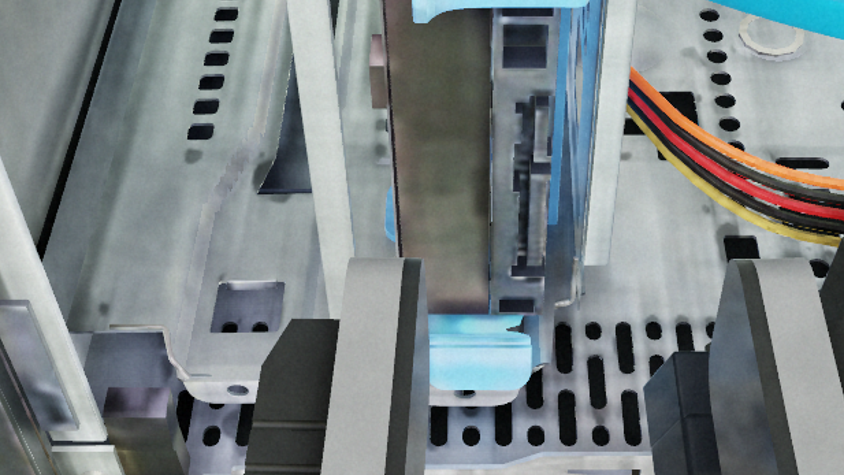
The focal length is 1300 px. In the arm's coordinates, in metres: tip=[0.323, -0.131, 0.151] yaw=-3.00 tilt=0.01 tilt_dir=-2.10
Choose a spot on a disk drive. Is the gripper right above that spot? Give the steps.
Disk drive: at (442, 69)
Where the gripper would land: (554, 3)
Gap right in the image ≈ -0.014 m
Gap up in the image ≈ -0.011 m
Image right, in the arm's axes = (cos(yaw), sin(yaw)) = (cos(-3.00), sin(-3.00)) = (-0.990, -0.141)
Image up, in the arm's axes = (-sin(yaw), cos(yaw)) = (0.141, -0.990)
Move = gap right × image right + gap up × image up = -0.014 × (-0.990, -0.141) + (-0.011) × (0.141, -0.990) = (0.012, 0.013) m
New position = tip + move = (0.323, -0.131) + (0.012, 0.013) = (0.335, -0.118) m
Length of the move = √(0.012² + 0.013²) = 0.018 m
Lined up (within 0.02 m)? 0.018 < 0.02, so yes
